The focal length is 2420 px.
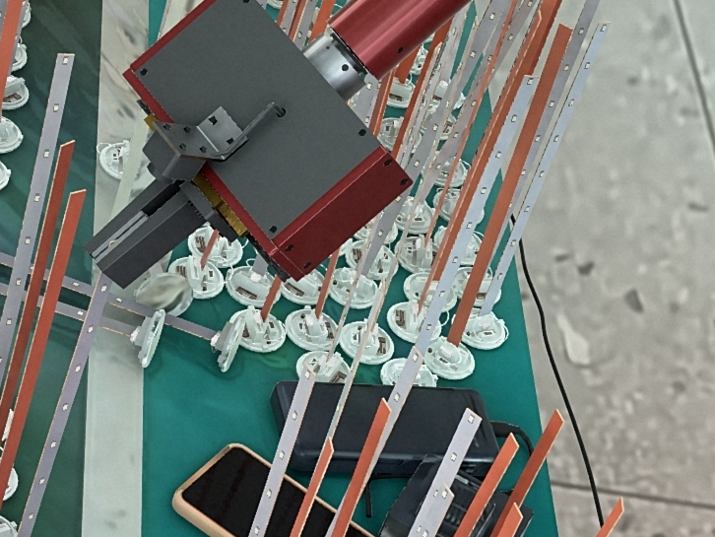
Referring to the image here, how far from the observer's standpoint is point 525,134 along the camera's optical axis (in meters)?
1.680

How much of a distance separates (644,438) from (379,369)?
120.4 cm

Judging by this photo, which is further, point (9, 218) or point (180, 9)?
point (9, 218)

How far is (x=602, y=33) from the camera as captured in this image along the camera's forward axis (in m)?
1.649

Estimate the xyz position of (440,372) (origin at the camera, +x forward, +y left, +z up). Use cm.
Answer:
(177.4, -6.1, -7.7)

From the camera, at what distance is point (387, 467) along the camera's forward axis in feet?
5.496

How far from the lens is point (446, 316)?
182.8cm

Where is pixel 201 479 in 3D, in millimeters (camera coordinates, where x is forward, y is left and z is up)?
(1615, 104, -141)

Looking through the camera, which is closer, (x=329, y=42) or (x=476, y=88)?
(x=329, y=42)

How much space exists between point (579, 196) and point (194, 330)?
1.587 meters

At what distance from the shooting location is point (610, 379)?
2975 millimetres

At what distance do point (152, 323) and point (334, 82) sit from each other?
1.386 ft

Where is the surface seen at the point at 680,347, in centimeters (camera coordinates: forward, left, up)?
(306.1, -40.7, -10.0)

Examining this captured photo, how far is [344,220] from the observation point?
1.279 m

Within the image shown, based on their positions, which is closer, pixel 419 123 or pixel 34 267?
pixel 34 267

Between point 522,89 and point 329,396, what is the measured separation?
27.1 centimetres

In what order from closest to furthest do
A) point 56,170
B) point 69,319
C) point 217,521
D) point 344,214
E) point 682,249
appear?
point 344,214
point 56,170
point 217,521
point 69,319
point 682,249

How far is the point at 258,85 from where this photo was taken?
1297 millimetres

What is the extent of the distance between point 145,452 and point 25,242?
191mm

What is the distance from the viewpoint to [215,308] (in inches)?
69.30

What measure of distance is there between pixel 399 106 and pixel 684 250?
1278 millimetres

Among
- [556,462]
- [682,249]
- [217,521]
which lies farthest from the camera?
[682,249]

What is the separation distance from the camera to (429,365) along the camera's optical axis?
1.777 metres
